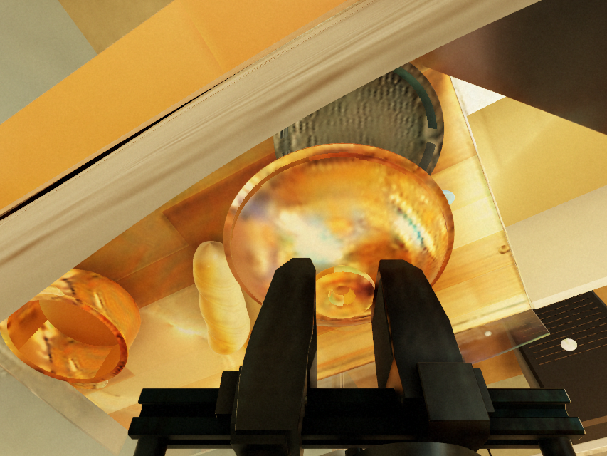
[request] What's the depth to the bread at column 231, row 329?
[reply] 28.0 cm
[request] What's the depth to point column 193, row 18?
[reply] 20.4 cm
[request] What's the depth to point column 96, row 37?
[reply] 71.2 cm
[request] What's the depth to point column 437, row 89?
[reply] 21.3 cm
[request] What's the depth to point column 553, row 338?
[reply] 63.2 cm
